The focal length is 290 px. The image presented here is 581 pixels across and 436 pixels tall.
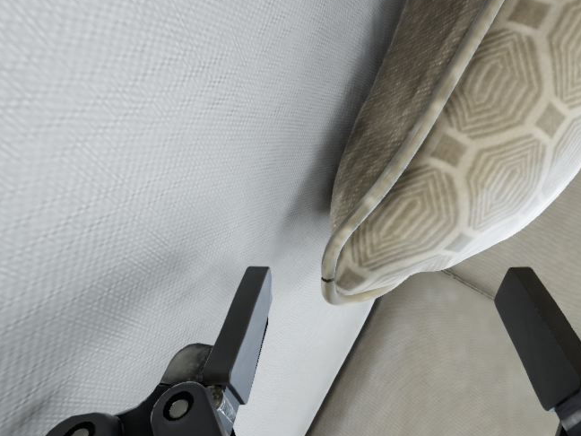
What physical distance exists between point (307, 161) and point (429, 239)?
0.218 ft

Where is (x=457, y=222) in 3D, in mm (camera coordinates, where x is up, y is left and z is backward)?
(-2, -72, -107)

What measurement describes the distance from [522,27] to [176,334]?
173mm

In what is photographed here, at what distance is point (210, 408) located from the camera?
68mm

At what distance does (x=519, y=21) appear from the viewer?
0.305 ft

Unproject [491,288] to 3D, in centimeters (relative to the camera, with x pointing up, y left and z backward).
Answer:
(-13.1, -37.4, -45.1)

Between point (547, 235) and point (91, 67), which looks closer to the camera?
point (91, 67)

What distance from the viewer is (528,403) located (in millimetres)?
337

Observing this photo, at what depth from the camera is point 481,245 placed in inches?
4.94

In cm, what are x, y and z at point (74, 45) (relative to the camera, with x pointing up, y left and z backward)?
(3.2, 3.7, -6.3)

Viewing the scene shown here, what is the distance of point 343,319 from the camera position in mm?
286

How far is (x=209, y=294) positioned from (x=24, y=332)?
50mm

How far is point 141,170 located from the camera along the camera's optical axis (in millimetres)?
81

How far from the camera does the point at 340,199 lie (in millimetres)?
133

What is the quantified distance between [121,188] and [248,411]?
0.16 m

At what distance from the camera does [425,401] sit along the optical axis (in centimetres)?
35.3

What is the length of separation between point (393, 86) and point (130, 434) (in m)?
0.15

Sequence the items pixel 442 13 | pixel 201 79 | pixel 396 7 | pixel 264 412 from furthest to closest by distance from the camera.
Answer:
pixel 264 412 → pixel 396 7 → pixel 442 13 → pixel 201 79

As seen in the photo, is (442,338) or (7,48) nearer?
(7,48)

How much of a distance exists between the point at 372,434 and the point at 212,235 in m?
0.39

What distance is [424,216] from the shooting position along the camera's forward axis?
10.7 cm

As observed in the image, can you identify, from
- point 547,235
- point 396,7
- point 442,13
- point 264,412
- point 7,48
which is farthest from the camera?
point 547,235

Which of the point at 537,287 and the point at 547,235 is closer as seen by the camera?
the point at 537,287
